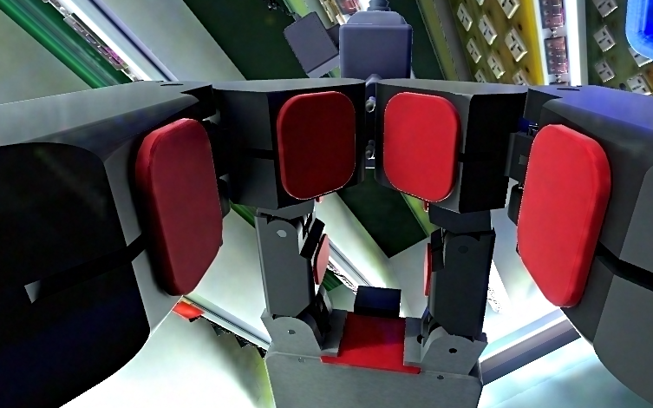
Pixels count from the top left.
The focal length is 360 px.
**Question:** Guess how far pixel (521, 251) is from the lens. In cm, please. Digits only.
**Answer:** 8.2

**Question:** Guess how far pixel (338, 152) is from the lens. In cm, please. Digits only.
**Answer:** 12.3

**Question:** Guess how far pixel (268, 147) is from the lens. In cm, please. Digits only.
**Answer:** 11.1

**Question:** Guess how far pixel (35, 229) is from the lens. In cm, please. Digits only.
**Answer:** 5.4

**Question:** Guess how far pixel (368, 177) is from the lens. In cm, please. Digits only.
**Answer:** 95.4

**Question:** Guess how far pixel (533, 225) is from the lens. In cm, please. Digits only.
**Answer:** 7.5

